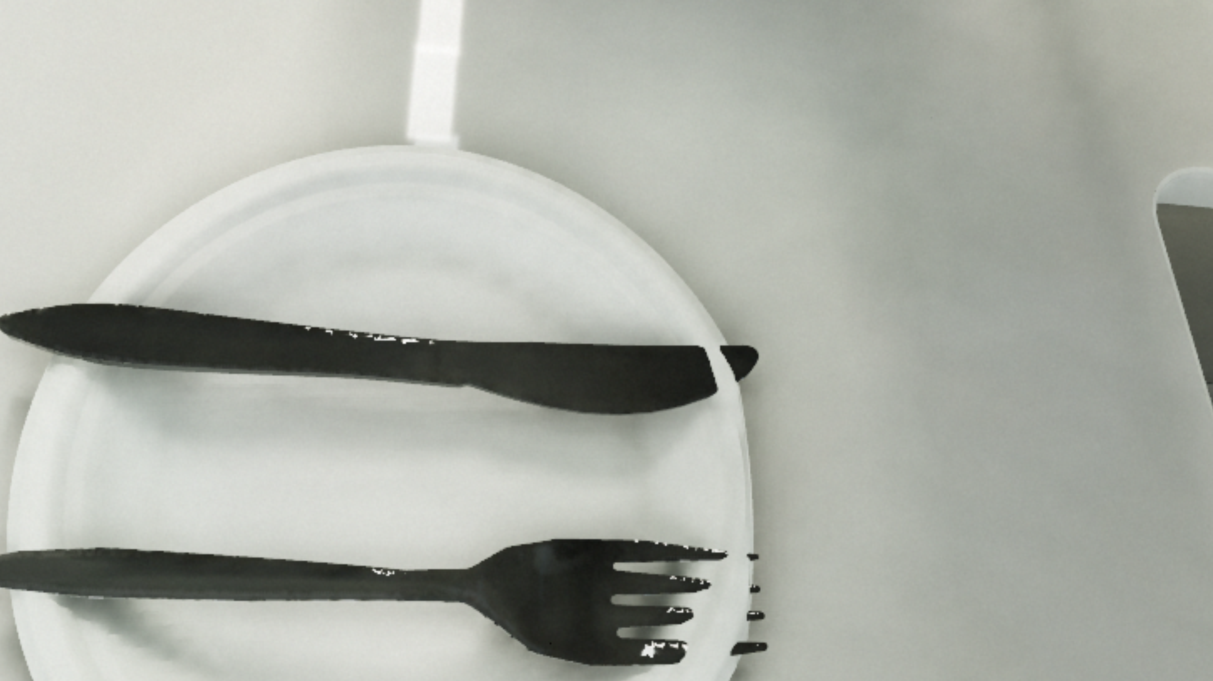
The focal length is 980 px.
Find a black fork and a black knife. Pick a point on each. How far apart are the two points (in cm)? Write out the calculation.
Black fork: at (530, 591), depth ≈ 19.2 cm
Black knife: at (139, 327), depth ≈ 20.5 cm
Offset in the image plane ≈ 9.6 cm
Depth offset = 20.5 − 19.2 = 1.3 cm
Straight-line distance = √(offset in the image plane² + depth offset²) = √(9.6² + 1.3²) = 9.7 cm
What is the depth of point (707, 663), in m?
0.188
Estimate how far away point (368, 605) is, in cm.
19.9
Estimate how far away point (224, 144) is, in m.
0.248
